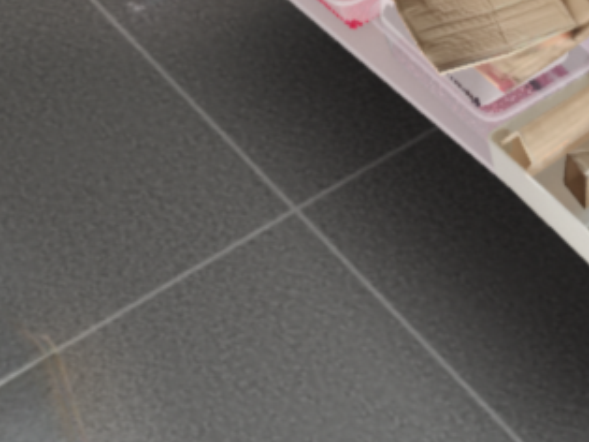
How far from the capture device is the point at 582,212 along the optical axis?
3210mm

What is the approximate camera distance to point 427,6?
322.4cm

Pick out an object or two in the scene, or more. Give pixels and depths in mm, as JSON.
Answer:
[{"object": "flat brown cardboard sheet", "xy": [522, 58], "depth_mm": 3186}]

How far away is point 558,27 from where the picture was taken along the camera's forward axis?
125.79 inches

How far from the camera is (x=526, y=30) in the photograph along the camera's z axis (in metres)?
3.197
